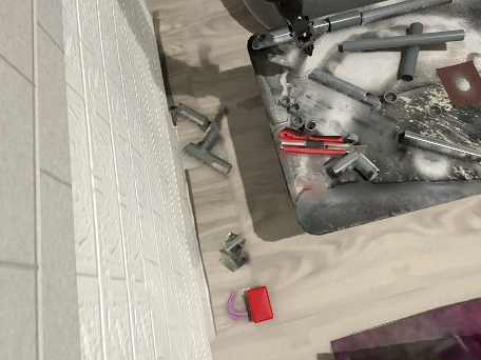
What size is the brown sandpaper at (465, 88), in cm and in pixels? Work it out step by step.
Real size ≈ 8.9 cm
Edges: (454, 65), (473, 103)
Apparent size = √((473 - 454)² + (103 - 65)²) = 42 px
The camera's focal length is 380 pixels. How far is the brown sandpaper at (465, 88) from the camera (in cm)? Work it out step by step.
Depth = focal length × real size / apparent size = 380 × 8.9 / 42 = 80.5 cm
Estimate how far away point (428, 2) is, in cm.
83.7
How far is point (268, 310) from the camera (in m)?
0.847
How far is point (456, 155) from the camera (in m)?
0.709
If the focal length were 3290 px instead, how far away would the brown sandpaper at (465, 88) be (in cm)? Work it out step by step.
Depth = focal length × real size / apparent size = 3290 × 8.9 / 42 = 697.2 cm
